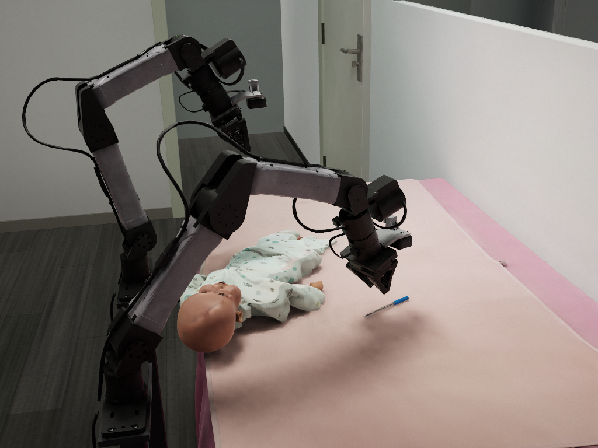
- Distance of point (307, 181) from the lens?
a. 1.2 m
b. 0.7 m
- a
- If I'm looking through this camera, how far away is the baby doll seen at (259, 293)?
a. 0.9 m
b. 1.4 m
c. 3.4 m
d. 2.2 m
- b
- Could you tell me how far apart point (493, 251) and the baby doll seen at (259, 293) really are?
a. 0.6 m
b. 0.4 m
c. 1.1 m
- a
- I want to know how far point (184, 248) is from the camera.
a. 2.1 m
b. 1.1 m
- b
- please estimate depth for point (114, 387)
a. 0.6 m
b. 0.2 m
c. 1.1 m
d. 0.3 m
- c
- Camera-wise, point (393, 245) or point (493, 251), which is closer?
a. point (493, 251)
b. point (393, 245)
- b
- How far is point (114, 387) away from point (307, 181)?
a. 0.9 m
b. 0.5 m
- b
